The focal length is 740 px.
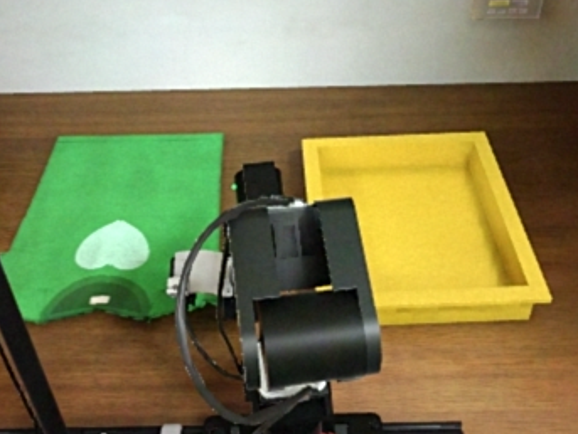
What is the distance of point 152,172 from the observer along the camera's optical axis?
3.991ft

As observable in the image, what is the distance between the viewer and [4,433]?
85.1 cm

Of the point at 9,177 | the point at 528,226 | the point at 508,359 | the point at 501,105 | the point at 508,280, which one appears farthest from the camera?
the point at 501,105

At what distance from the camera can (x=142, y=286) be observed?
1.03 metres

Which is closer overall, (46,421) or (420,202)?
(46,421)

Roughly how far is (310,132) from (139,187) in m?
0.32

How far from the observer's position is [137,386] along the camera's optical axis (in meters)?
0.92

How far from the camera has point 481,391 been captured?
90.5cm

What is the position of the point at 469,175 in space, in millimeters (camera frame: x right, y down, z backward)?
(292, -67, -1196)

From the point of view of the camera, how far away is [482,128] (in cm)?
129.6

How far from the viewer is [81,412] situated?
89.1 centimetres

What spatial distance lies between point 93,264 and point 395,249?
43.8 cm

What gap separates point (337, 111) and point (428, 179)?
24.3 cm

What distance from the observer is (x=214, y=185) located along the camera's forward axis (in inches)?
46.76

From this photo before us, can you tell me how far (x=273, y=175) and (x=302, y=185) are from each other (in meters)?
0.39

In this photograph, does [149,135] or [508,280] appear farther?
[149,135]

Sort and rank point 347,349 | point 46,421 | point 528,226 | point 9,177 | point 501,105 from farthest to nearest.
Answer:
point 501,105 → point 9,177 → point 528,226 → point 46,421 → point 347,349

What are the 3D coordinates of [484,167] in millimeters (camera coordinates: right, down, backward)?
(298, -76, -1127)

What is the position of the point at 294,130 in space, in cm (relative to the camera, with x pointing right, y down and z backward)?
(0.9, -15.4, -130.4)

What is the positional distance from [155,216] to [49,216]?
167 millimetres

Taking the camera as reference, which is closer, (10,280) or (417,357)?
(417,357)

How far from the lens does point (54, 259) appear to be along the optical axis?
107.3cm

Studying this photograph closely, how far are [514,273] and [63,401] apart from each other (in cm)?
60.9
